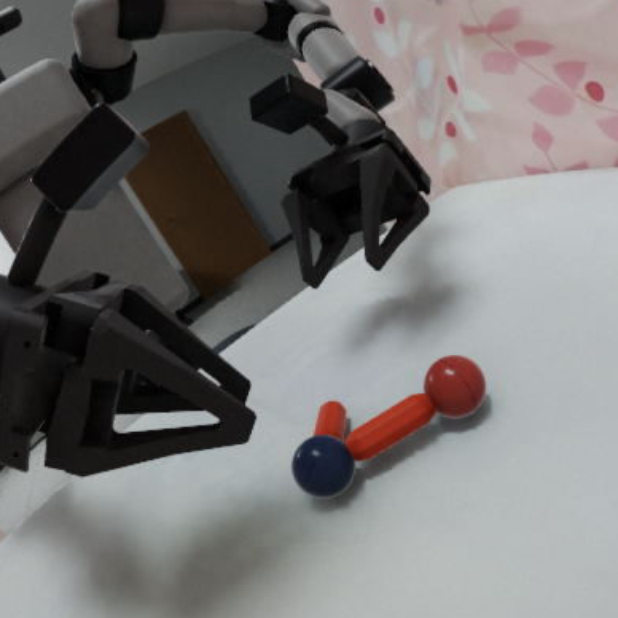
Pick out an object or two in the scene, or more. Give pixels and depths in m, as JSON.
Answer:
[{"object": "red stick", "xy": [379, 426], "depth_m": 0.228}, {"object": "red ball", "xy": [449, 389], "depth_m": 0.221}, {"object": "dark blue ball", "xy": [322, 467], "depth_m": 0.217}]

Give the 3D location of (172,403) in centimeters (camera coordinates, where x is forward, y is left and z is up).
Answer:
(22.0, 7.0, -4.6)

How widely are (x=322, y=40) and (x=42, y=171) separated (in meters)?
0.460

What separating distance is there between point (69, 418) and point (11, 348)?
0.036m

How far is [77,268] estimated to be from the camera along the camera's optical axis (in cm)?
53.7

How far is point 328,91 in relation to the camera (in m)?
0.402

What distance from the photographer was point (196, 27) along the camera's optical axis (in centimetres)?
55.4

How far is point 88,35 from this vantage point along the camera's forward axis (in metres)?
0.473

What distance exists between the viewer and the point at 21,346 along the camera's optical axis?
0.134 m

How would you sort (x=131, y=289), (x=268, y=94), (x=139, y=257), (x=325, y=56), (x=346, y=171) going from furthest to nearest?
(x=139, y=257)
(x=325, y=56)
(x=346, y=171)
(x=268, y=94)
(x=131, y=289)

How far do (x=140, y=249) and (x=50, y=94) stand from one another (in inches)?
9.83

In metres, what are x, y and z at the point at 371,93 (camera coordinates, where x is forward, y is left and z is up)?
(0.432, -0.061, 0.225)

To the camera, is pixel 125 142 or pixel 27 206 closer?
pixel 125 142

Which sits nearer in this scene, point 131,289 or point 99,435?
point 99,435

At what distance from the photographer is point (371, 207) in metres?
0.300

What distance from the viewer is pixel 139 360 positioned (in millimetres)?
159

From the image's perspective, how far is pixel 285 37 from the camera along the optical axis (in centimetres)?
60.5
